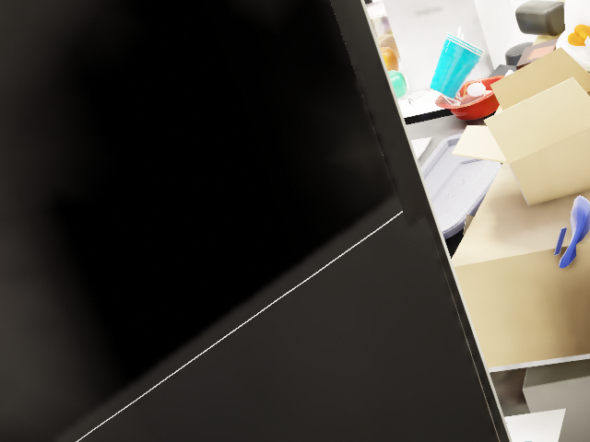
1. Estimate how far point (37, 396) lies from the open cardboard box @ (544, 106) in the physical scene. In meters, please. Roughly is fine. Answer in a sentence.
That's roughly 0.9 m.
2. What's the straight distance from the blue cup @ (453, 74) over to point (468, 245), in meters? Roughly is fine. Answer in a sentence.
It's about 1.2 m.
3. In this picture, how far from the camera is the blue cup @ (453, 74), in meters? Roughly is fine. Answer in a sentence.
It's 3.6 m away.
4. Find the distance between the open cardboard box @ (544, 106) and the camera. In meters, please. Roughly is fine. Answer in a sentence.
The depth is 2.4 m.
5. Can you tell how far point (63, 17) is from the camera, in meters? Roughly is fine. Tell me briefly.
Maybe 2.1 m.
